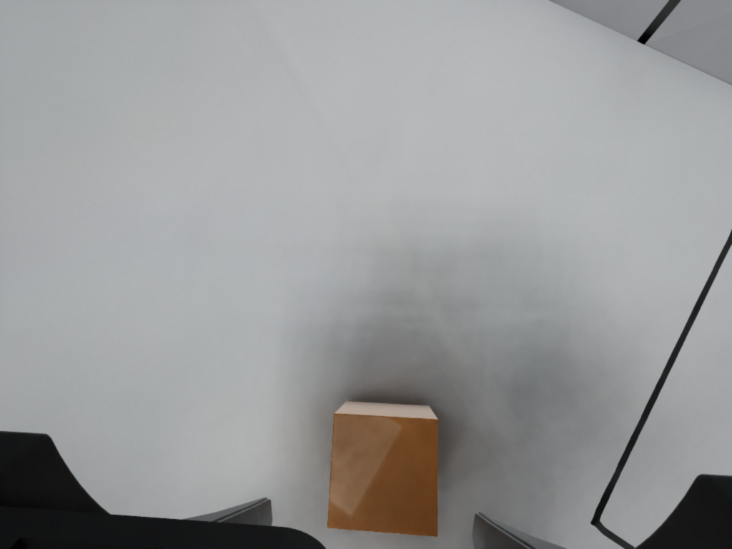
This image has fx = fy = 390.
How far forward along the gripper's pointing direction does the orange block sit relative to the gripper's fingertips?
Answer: approx. 0.7 centimeters
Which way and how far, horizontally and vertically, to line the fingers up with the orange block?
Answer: right by 0.8 centimeters, then up by 1.6 centimeters
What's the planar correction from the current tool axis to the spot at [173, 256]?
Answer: left by 11.1 centimeters, then up by 7.1 centimeters
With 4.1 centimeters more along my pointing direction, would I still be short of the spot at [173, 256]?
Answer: yes
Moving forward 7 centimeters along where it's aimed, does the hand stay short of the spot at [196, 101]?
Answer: yes
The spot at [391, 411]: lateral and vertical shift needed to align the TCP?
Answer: right by 0.7 centimeters, then up by 2.5 centimeters
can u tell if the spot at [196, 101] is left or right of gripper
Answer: left
